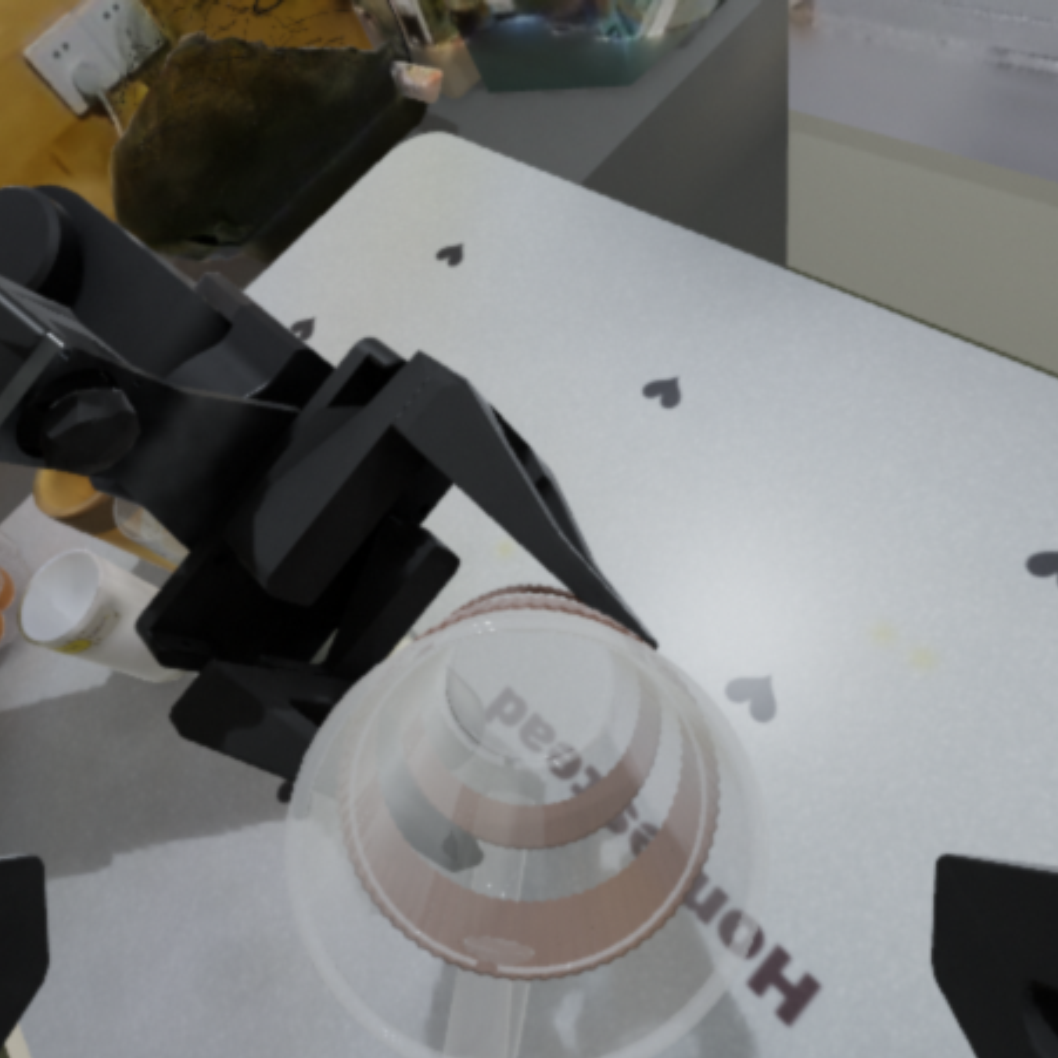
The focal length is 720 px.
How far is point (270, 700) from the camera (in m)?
0.17
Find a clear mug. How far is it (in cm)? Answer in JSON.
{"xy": [550, 775], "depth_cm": 21.7}
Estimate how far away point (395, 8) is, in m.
1.00
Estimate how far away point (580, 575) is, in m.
0.17
